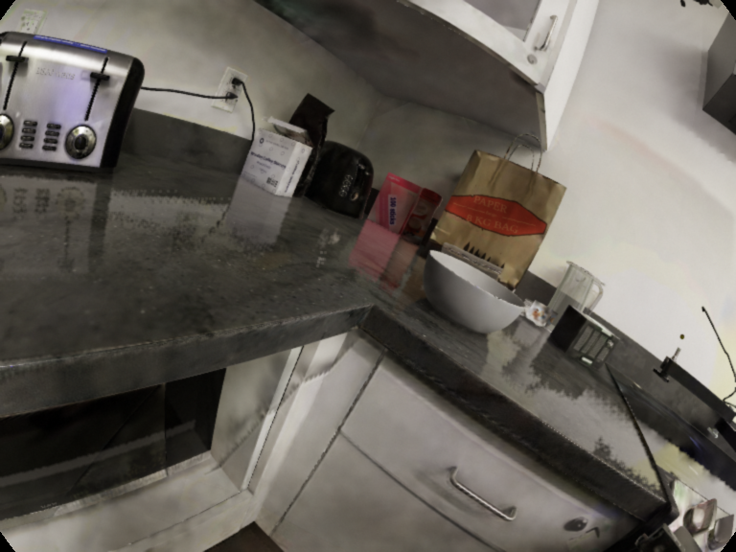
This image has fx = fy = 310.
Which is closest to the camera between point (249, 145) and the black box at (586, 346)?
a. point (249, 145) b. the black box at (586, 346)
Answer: b.
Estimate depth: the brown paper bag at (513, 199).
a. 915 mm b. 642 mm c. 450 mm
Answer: b.
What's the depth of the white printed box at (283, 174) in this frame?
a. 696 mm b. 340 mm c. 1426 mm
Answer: a.
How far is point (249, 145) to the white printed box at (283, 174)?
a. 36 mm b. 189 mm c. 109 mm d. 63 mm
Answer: b.
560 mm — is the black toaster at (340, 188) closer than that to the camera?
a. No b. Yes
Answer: a.
